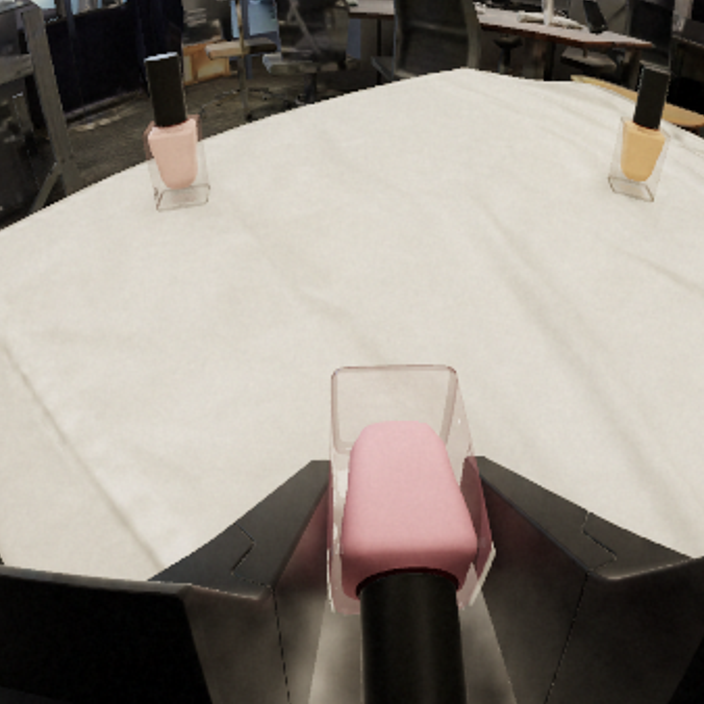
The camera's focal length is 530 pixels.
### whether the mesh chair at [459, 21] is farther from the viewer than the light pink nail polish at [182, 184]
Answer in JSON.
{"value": true}

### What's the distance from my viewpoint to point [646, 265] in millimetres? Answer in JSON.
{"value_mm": 217}

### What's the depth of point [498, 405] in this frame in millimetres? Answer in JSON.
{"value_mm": 150}

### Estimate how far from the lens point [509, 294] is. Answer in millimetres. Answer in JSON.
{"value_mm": 199}

